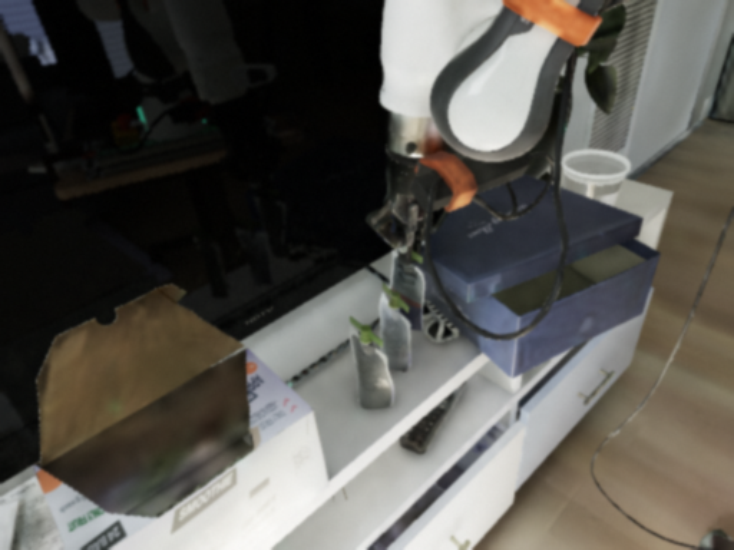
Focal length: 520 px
I'm trying to figure out if the snack pouch at pixel <399, 353> or the spot at pixel <488, 519> is closer to the camera. Which?
Answer:
The snack pouch at pixel <399, 353>
what depth is the spot at pixel <499, 55> at
Answer:
39.5 centimetres
camera to the cardboard box at pixel <146, 401> distance pls
Answer:
56.2 centimetres
I need to know which is nearer the camera, the spot at pixel <493, 317> or the spot at pixel <59, 142>.
Answer:
The spot at pixel <59, 142>
